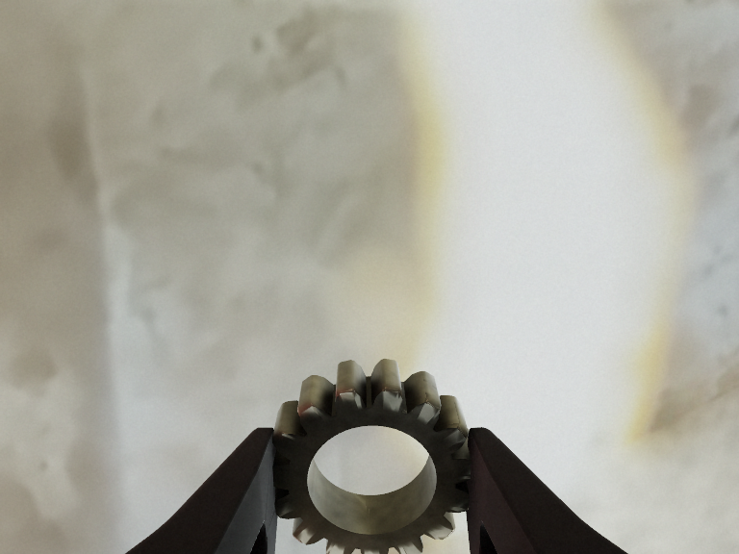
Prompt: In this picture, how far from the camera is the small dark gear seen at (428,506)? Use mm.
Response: Approximately 111 millimetres.

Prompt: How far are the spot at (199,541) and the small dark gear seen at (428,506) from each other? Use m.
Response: I get 0.05 metres.

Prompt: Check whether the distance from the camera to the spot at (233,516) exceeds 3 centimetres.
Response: Yes.

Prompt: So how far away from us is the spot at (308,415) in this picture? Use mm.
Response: 106 millimetres from the camera.

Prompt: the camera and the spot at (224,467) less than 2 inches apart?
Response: No.

